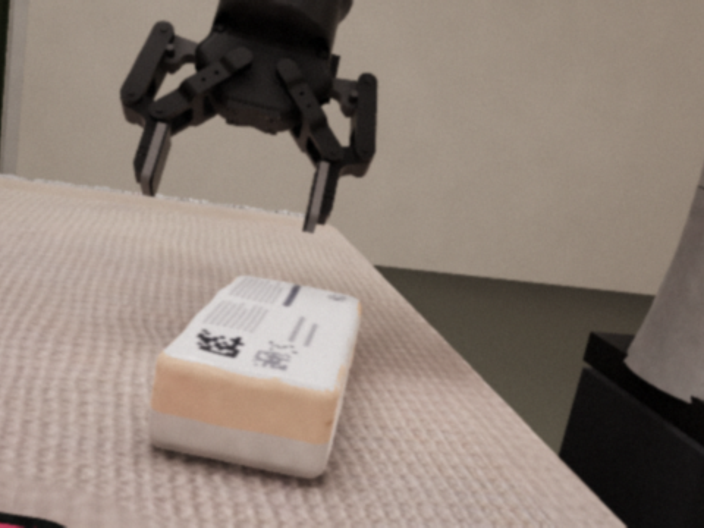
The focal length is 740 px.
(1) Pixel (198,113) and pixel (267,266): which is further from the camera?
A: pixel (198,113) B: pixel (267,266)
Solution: B
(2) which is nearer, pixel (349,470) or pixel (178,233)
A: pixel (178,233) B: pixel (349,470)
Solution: B
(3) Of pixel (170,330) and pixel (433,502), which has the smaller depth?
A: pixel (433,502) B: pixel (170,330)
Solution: A
